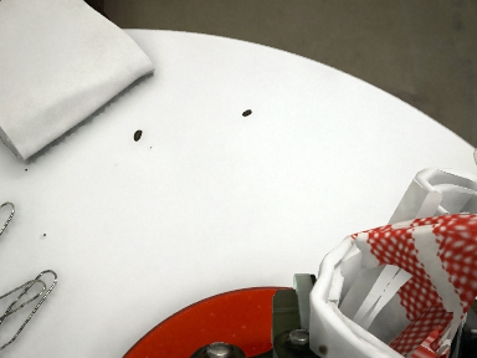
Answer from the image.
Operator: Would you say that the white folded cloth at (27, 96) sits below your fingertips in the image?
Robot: No.
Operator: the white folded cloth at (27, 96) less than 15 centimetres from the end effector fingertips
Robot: No.
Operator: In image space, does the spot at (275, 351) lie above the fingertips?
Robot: No.
